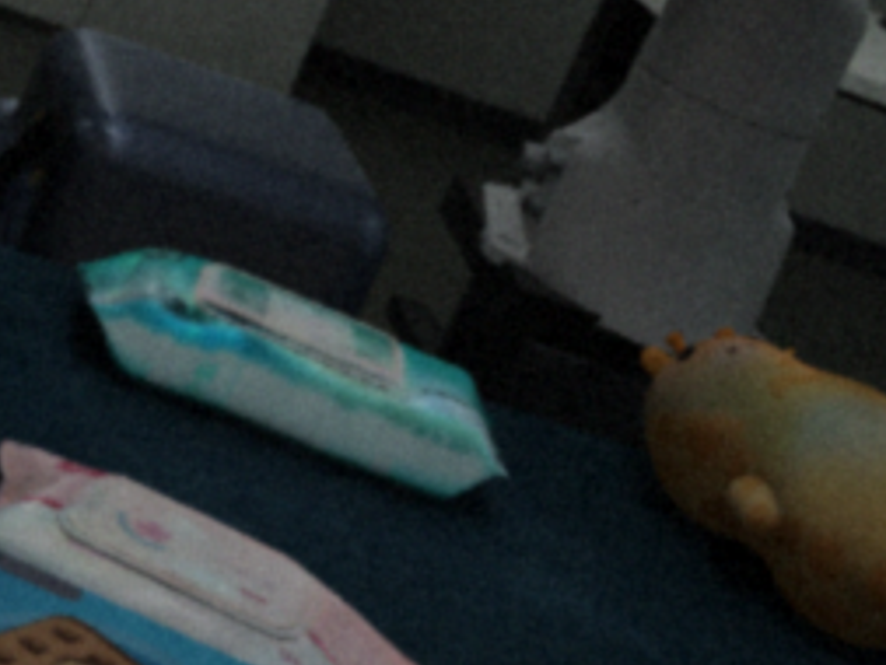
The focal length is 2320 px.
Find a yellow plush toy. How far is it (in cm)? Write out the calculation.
Pixel: (779, 442)
Endpoints: (793, 608), (875, 392)
Apparent size = √((875 − 793)² + (608 − 392)²) = 231 px
True size ≈ 11.0 cm
Distance = focal length × true size ÷ apparent size = 2320 × 11.0 ÷ 231 = 110.5 cm
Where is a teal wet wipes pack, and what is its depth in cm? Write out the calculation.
Pixel: (260, 383)
Endpoints: (84, 285), (500, 451)
Apparent size = √((500 − 84)² + (451 − 285)²) = 448 px
True size ≈ 20.1 cm
Distance = focal length × true size ÷ apparent size = 2320 × 20.1 ÷ 448 = 104.1 cm
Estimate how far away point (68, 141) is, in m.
1.321
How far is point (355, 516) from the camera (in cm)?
100.2
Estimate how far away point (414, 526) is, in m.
1.017
